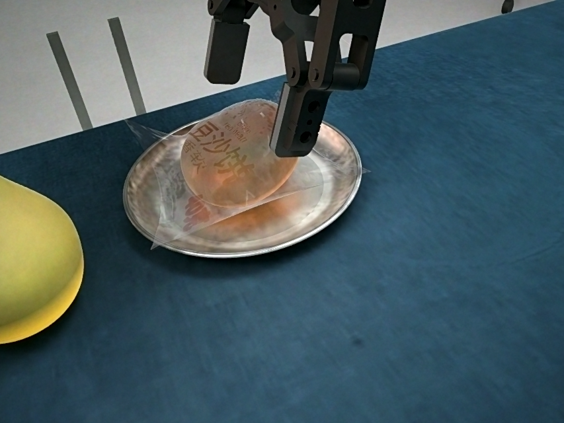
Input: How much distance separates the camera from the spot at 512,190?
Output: Approximately 31.8 centimeters
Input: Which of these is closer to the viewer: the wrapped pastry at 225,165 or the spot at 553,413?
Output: The spot at 553,413
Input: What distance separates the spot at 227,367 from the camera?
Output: Approximately 24.8 centimeters
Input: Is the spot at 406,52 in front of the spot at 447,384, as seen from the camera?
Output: Nope
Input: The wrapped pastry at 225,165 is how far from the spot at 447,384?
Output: Approximately 15.3 centimeters
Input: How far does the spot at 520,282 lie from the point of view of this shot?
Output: Approximately 26.8 centimeters
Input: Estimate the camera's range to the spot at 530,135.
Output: Approximately 35.5 centimeters
